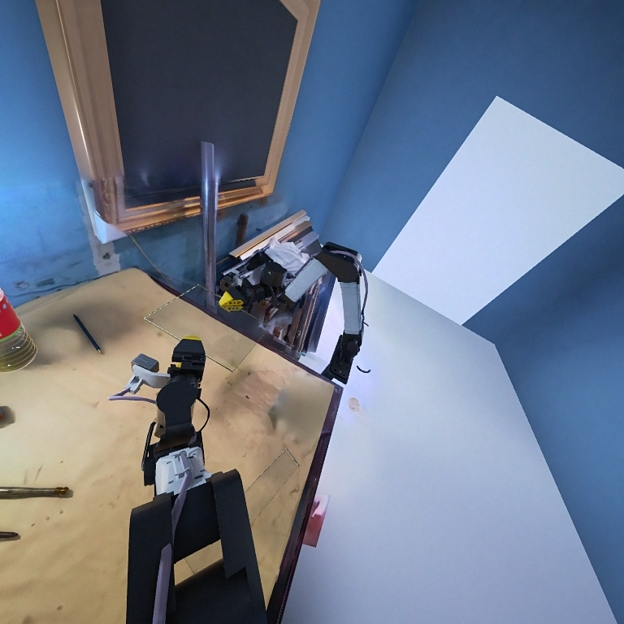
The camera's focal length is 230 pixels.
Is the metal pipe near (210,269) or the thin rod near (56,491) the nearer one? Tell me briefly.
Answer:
The thin rod sits closer.
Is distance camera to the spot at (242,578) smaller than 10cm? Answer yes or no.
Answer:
No
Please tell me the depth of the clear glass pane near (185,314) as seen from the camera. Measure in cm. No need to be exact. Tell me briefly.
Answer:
The clear glass pane near (185,314) sits about 62cm away.
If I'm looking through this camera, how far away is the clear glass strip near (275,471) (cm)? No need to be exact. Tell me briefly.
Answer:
It's about 55cm away.
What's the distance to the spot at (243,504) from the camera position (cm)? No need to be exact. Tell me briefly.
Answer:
About 22cm.
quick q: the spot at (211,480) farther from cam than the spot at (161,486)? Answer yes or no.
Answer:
No
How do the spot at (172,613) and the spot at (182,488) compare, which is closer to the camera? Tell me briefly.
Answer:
The closer one is the spot at (172,613).
